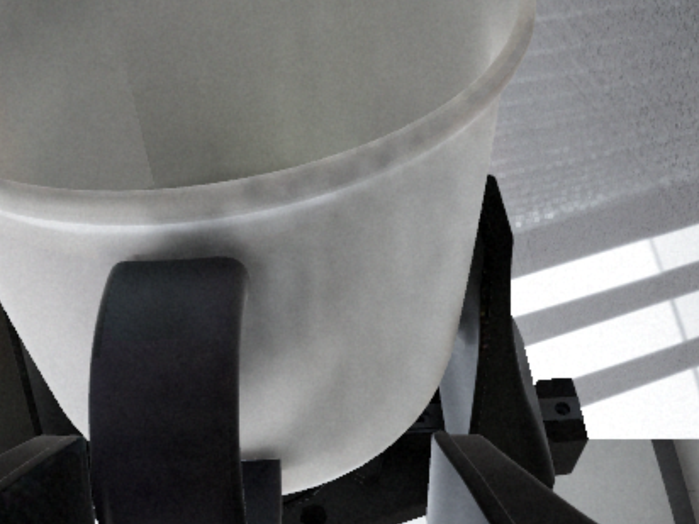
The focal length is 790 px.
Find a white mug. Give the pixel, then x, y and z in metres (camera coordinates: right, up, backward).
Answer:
(201, 33), at (-0.031, 0.048, -0.161)

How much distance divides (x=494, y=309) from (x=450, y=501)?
7.1 centimetres

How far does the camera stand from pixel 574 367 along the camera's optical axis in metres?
1.029

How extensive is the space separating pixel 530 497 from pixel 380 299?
4.2 centimetres

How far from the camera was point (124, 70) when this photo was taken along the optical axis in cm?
15.9

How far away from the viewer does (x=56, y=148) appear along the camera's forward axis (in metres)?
0.154

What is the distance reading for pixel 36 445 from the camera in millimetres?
85

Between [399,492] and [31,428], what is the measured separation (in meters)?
0.088

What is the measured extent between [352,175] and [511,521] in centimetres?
3.7

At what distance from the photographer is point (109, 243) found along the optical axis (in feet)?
0.275

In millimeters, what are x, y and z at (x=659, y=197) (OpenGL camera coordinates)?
(272, 59, -662)

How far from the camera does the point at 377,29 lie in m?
0.151

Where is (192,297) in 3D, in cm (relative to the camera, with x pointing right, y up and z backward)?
(-1.6, -0.4, -8.1)

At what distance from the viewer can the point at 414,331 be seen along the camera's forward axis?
11.9cm

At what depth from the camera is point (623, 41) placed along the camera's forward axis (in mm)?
641
